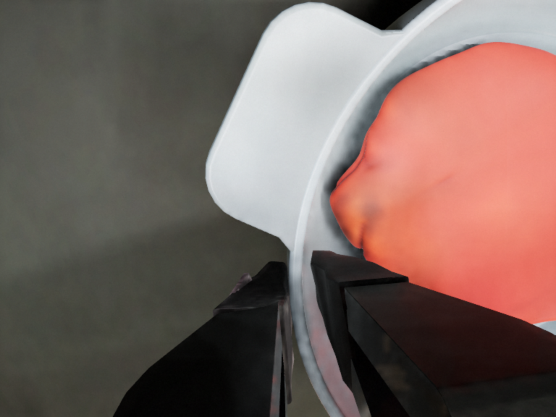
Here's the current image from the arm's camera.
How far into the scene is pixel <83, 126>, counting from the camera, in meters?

0.178 meters from the camera.

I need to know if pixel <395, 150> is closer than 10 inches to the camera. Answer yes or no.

yes

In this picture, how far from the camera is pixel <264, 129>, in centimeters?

Its depth is about 11.3 centimeters.

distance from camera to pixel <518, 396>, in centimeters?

About 7.1 centimeters from the camera.

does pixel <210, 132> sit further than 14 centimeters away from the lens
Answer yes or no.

yes

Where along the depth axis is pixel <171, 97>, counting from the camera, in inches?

About 7.0 inches.

